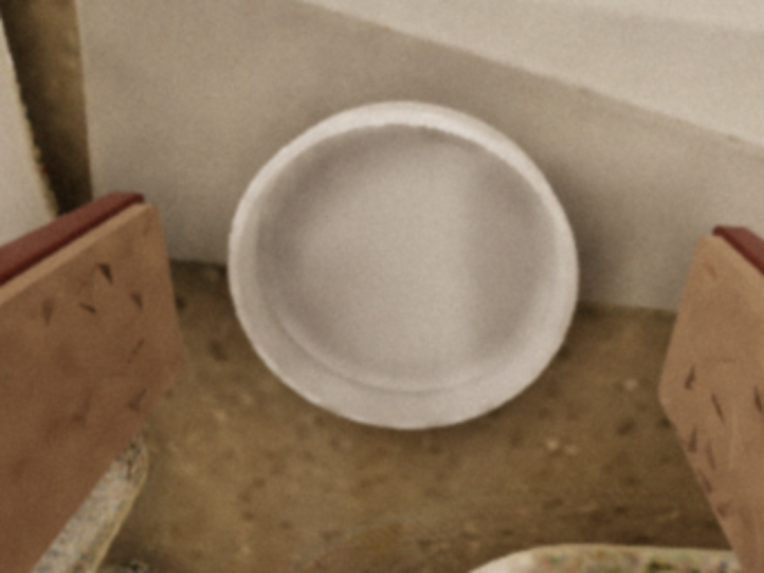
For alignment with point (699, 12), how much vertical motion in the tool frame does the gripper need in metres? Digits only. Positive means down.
-0.032
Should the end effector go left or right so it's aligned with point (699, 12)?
right
